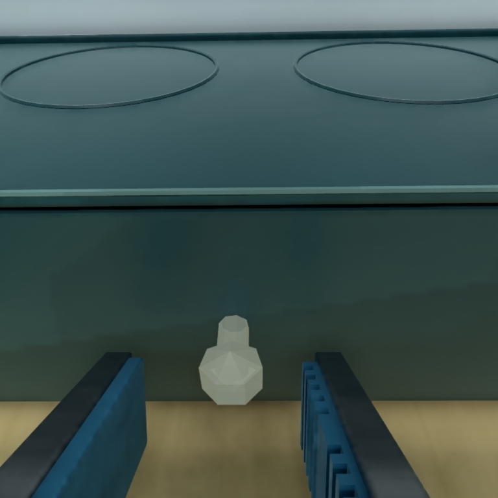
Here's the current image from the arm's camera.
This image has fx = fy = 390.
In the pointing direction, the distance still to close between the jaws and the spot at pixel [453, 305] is 1 centimetre.
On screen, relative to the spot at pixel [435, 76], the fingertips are lower.
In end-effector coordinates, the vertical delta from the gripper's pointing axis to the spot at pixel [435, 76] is 8 centimetres up.
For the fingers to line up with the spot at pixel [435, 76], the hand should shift 7 centimetres to the right.
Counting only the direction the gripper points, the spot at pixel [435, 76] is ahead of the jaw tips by 6 centimetres.
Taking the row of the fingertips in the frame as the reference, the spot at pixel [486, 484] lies below it.
